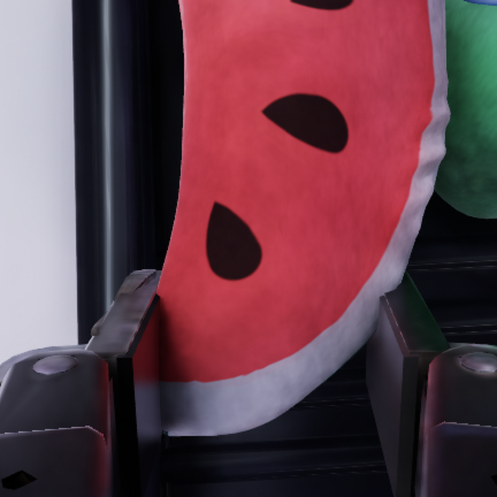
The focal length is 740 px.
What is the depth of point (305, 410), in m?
0.192
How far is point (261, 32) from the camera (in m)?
0.113
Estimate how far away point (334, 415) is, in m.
0.192
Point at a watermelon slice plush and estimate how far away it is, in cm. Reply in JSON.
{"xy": [252, 298], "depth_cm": 10.9}
